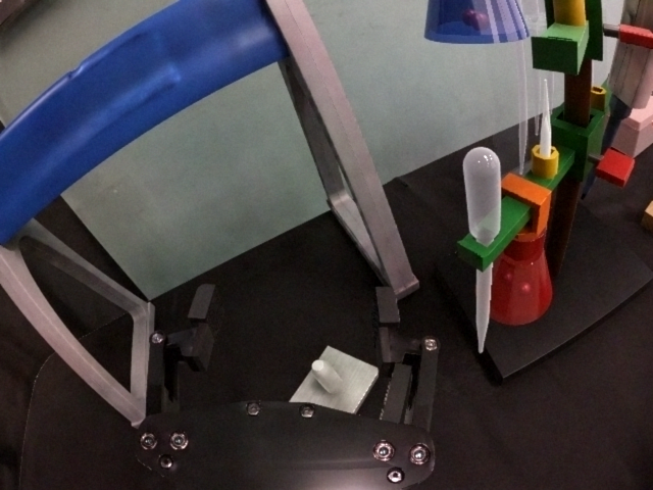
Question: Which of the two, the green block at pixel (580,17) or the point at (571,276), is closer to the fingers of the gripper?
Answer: The green block at pixel (580,17).

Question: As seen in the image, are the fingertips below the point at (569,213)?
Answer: Yes.

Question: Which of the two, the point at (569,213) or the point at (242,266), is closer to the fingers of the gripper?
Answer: The point at (569,213).

